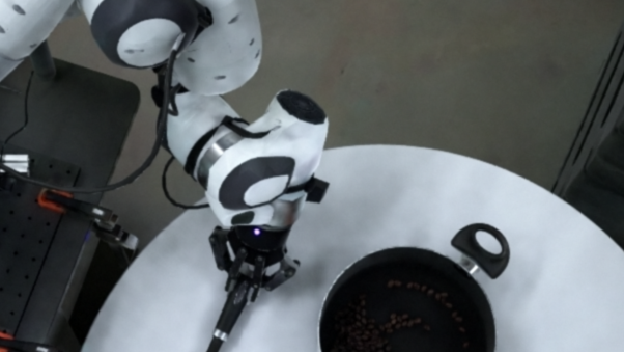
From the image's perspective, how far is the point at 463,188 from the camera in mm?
2286

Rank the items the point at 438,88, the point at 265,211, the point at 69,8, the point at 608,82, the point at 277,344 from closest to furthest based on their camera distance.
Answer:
the point at 69,8 → the point at 265,211 → the point at 277,344 → the point at 608,82 → the point at 438,88

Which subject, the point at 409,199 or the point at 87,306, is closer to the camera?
the point at 409,199

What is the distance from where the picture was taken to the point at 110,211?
2038 millimetres

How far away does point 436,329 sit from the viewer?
221.6cm

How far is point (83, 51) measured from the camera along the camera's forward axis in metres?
3.12

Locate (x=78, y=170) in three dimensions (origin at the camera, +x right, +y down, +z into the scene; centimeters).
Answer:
(-31.2, -0.7, 209.1)

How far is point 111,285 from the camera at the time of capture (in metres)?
2.90

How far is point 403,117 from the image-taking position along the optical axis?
310.2 centimetres

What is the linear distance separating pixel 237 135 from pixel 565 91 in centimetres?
133.4

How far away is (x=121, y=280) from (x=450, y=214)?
483mm

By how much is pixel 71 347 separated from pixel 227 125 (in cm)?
81.9

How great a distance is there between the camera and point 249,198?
195.1 centimetres

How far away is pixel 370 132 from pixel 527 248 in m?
0.87

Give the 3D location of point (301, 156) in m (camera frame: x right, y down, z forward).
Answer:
(-0.014, -0.025, 1.986)

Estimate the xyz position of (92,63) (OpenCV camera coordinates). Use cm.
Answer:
(-43.6, -22.3, 311.0)

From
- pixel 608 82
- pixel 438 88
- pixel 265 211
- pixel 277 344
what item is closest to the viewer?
pixel 265 211

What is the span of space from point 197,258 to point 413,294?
0.31 metres

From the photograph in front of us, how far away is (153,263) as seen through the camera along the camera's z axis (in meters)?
2.23

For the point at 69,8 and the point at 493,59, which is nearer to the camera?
the point at 69,8

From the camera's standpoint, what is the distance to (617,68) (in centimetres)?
269.9

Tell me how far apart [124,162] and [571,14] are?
0.96m

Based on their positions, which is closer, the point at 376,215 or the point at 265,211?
the point at 265,211
